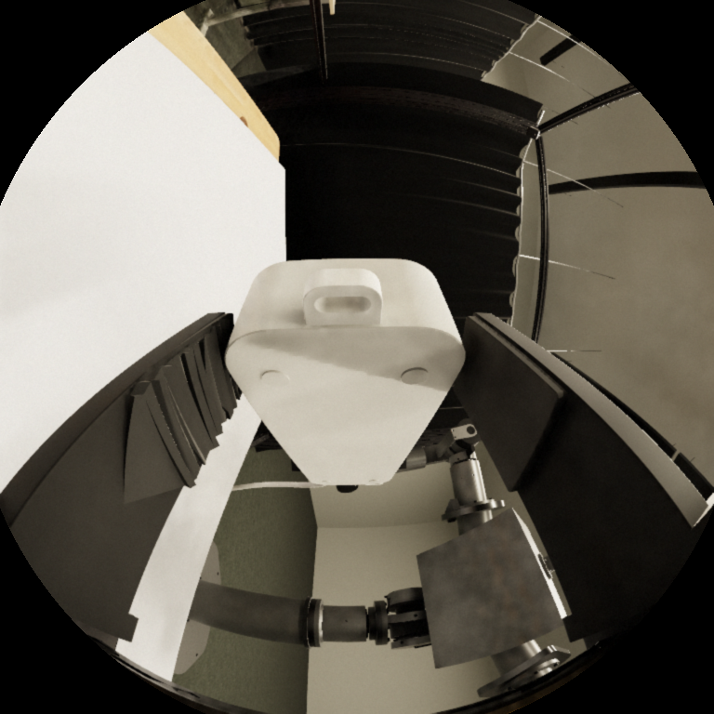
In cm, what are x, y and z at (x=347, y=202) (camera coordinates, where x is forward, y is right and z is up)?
(147.7, -6.1, 96.6)

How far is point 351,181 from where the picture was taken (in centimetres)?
144.7

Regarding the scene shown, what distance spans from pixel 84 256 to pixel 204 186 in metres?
0.182

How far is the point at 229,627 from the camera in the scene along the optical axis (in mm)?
332

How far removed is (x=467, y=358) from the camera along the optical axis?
77 mm

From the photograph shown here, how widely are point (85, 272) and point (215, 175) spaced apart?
0.218 meters

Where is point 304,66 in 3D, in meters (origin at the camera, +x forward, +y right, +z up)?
(0.842, -0.298, 1.647)

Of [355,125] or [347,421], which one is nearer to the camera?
[347,421]

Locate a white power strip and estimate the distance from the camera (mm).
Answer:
[315, 352], 66 mm

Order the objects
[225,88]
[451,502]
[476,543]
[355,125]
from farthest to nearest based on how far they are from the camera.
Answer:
1. [355,125]
2. [451,502]
3. [476,543]
4. [225,88]

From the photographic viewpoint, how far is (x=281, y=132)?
4.063ft

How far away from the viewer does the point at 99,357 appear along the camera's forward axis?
115mm

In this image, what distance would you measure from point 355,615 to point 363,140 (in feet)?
7.137

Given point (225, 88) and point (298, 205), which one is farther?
point (298, 205)

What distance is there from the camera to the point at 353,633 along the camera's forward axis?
1.174ft

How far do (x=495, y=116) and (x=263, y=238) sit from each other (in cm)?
156.0

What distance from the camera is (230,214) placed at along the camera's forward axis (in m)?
0.296

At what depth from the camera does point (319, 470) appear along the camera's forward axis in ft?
0.563
